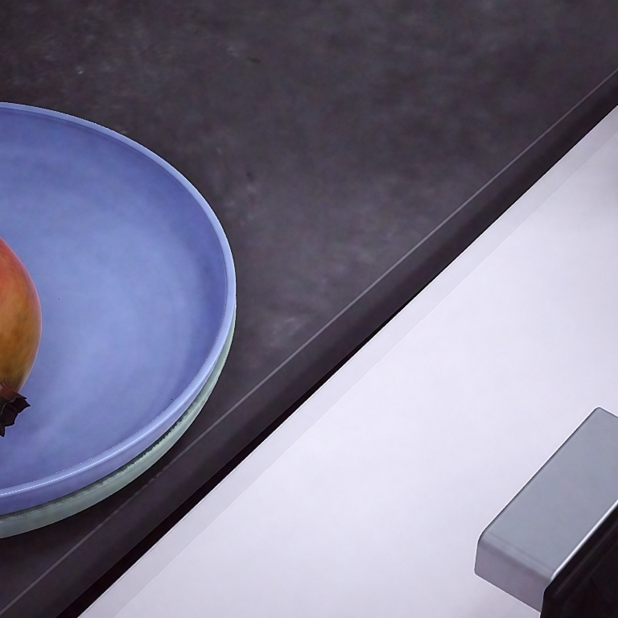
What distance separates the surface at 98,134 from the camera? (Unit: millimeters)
820
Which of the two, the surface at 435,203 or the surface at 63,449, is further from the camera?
surface at 435,203
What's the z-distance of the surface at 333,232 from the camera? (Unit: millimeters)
843
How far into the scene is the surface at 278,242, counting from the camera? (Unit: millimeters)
838
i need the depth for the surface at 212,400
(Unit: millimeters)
782
